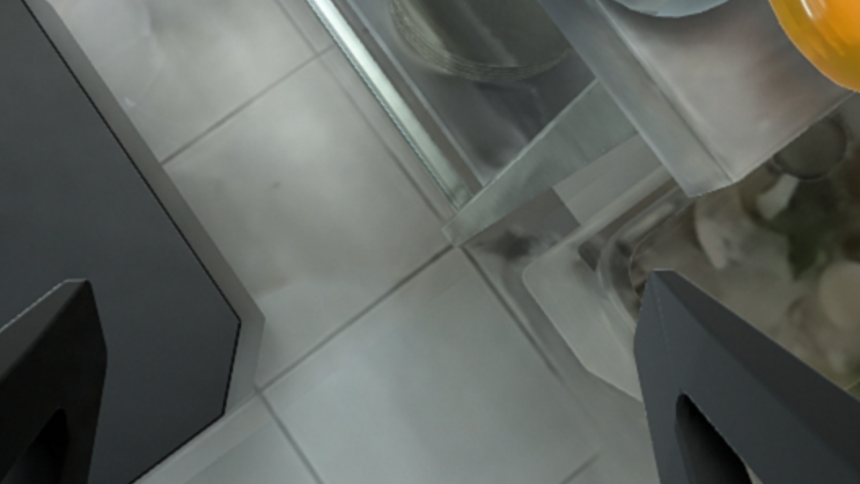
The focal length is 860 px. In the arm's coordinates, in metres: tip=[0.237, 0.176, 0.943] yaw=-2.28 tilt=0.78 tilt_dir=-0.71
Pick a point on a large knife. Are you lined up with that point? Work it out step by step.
Large knife: at (846, 8)
Where the gripper would land if it went straight down: (364, 304)
Error right in the image ≈ 0.119 m
Error up in the image ≈ 0.069 m
Image right, in the arm's axes = (cos(yaw), sin(yaw)) = (cos(-2.28), sin(-2.28)) = (-0.651, -0.759)
Image up, in the arm's axes = (-sin(yaw), cos(yaw)) = (0.759, -0.651)
Move = error right × image right + error up × image up = 0.119 × (-0.651, -0.759) + 0.069 × (0.759, -0.651) = (-0.025, -0.135) m
Goal = tip + move = (0.237, 0.176) + (-0.025, -0.135) = (0.212, 0.041) m
Length of the move = √((-0.025)² + (-0.135)²) = 0.137 m
Lined up (within 0.02 m)? 0.137 ≥ 0.02, so no
